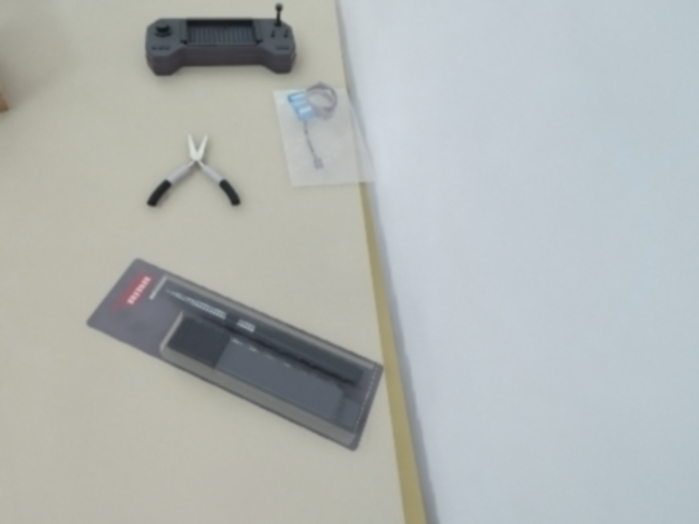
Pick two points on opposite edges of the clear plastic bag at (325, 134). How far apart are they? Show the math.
True size ≈ 11.2 cm
Edges: (283, 143), (360, 128)
Size in pixels = √((360 − 283)² + (143 − 128)²) = 78 px
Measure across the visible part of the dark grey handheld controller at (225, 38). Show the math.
True size ≈ 21.5 cm
Edges: (145, 40), (293, 38)
Size in pixels = √((293 − 145)² + (40 − 38)²) = 148 px
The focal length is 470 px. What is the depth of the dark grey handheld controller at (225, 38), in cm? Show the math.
Distance = focal length × true size / size in pixels = 470 × 21.5 / 148 = 68.3 cm
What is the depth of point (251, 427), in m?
0.421
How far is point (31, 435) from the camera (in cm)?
40.2
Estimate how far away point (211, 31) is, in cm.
72.0
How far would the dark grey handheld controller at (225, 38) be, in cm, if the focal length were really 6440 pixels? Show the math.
Distance = focal length × true size / size in pixels = 6440 × 21.5 / 148 = 935.5 cm
